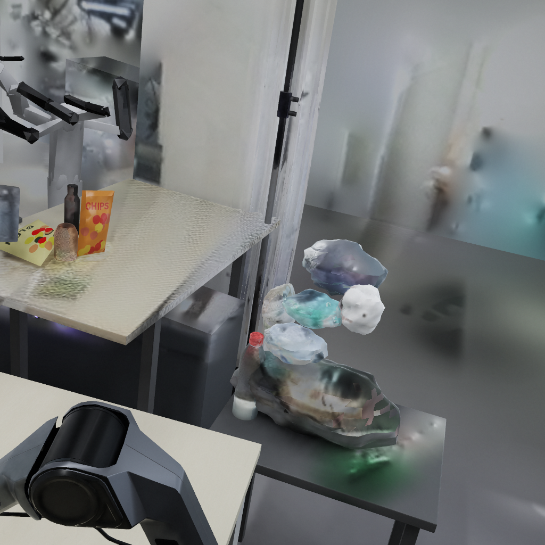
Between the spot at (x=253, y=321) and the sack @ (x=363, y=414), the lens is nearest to the sack @ (x=363, y=414).
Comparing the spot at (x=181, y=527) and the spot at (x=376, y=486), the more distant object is the spot at (x=376, y=486).
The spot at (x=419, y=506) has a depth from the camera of 133 cm.
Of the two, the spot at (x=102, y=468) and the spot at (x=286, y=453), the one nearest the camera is the spot at (x=102, y=468).
